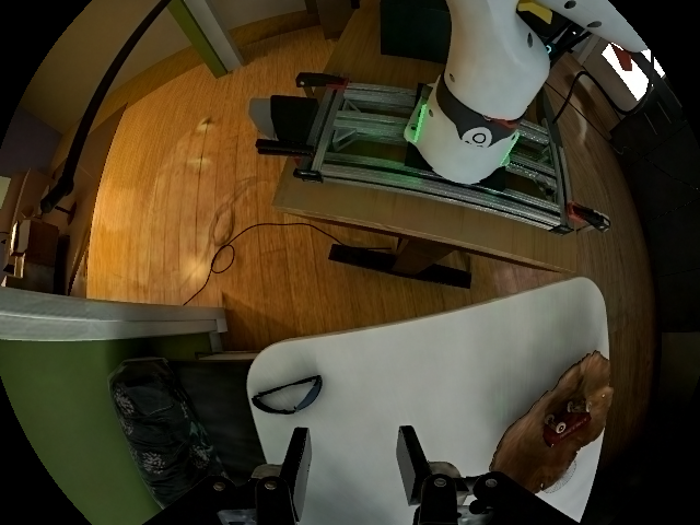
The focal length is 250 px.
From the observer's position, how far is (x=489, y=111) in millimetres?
210

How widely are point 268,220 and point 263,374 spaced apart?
95.0 cm

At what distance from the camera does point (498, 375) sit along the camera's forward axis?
35.4cm

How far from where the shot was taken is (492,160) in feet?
1.007

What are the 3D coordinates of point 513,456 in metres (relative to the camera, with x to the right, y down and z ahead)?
(0.292, 0.346, 0.290)

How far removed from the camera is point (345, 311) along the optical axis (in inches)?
43.65

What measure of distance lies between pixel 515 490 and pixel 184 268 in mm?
1532

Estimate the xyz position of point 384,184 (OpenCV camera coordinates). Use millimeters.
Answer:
(57, -129, 402)

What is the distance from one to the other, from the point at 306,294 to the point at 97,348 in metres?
0.883

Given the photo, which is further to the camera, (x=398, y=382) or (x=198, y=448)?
(x=198, y=448)

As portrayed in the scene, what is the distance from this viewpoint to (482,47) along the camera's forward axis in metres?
0.143

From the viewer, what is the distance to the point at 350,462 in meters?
0.353

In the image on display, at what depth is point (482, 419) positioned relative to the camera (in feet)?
1.123

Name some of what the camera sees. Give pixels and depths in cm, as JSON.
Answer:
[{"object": "red toy", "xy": [559, 432], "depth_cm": 26.2}, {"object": "black sunglasses", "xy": [313, 396], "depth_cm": 36.3}]

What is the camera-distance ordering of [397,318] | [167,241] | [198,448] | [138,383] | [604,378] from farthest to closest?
1. [167,241]
2. [397,318]
3. [198,448]
4. [138,383]
5. [604,378]

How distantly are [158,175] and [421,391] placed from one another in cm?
197.4

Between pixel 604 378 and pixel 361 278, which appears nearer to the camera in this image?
pixel 604 378

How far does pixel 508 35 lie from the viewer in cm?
11.7
